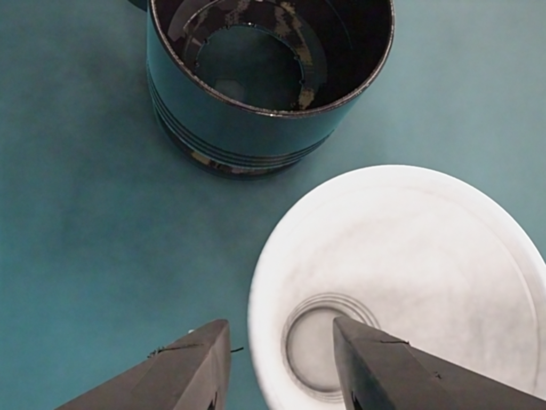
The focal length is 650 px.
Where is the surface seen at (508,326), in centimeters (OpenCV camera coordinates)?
(6.5, 3.3, 18.0)

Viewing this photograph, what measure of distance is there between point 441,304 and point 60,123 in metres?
0.15

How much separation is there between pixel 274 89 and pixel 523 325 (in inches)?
5.13

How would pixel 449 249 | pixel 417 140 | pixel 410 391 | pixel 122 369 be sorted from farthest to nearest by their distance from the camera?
pixel 417 140 → pixel 122 369 → pixel 449 249 → pixel 410 391

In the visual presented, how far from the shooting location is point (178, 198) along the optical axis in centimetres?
23.6

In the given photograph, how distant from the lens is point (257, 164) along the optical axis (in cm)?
21.8

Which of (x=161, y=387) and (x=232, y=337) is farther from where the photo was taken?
(x=232, y=337)

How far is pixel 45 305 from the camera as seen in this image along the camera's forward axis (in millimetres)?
217

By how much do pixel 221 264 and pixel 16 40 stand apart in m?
0.11

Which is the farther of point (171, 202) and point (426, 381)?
point (171, 202)

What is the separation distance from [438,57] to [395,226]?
11.2 cm

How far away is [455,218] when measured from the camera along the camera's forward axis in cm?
18.0

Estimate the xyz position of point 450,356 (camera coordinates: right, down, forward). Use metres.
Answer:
(0.054, 0.046, 0.198)

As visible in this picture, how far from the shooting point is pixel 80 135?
0.24 m

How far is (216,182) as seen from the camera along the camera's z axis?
241 millimetres

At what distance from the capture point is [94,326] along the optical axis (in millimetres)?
218

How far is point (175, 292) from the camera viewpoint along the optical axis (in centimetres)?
22.6
